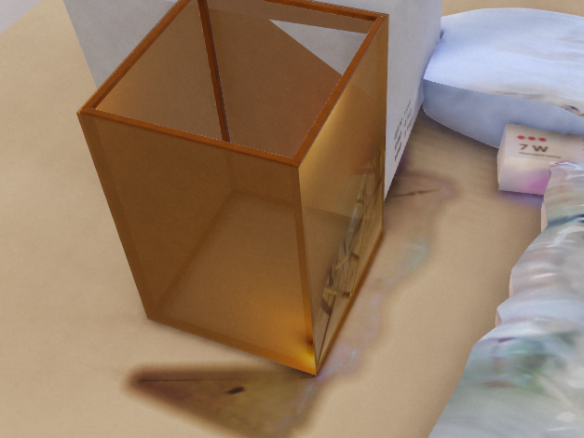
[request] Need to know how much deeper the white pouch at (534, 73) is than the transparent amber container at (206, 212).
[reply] 18.7 centimeters
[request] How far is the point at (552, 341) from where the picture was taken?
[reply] 48.7 centimeters
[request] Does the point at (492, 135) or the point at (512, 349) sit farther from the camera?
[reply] the point at (492, 135)
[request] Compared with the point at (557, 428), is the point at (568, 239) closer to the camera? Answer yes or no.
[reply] no
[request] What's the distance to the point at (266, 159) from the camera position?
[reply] 41.0 centimeters
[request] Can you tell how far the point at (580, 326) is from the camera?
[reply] 49.4 centimeters
